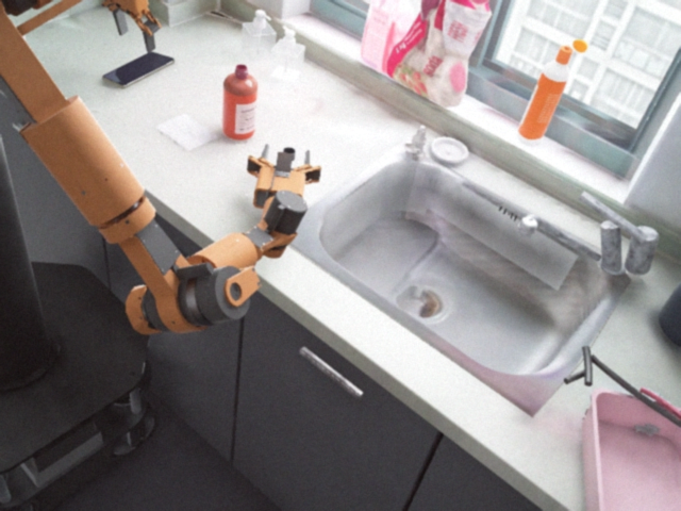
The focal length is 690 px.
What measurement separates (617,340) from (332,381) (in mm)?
499

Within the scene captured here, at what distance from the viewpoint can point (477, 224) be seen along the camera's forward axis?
4.837 ft

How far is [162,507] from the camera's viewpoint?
1698 millimetres

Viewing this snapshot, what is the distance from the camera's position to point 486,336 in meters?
1.36

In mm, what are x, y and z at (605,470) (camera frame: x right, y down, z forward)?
(384, 310, 998)

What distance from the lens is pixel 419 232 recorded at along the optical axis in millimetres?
1546

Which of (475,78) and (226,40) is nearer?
(475,78)

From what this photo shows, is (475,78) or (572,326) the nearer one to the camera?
(572,326)

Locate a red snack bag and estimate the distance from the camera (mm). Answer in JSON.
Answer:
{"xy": [441, 47], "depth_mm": 1484}

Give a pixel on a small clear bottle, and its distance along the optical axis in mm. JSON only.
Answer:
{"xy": [251, 44], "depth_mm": 1625}

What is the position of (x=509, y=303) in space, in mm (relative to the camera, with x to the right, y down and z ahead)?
(350, 101, 1433)

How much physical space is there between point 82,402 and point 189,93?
27.57 inches

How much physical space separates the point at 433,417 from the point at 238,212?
1.701 feet

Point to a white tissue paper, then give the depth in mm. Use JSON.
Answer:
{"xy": [190, 139], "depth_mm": 1404}

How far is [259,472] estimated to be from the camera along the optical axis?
162.0cm

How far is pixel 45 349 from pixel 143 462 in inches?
19.04

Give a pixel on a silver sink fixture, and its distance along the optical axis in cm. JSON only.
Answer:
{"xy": [412, 149], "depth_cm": 139.3}

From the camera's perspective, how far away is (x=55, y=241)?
1.75 m

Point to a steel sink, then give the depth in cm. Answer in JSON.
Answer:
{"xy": [527, 301], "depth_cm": 144.0}

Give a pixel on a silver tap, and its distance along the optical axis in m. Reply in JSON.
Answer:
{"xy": [633, 265], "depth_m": 1.270}

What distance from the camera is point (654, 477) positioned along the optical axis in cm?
100.1

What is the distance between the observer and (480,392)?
42.05 inches
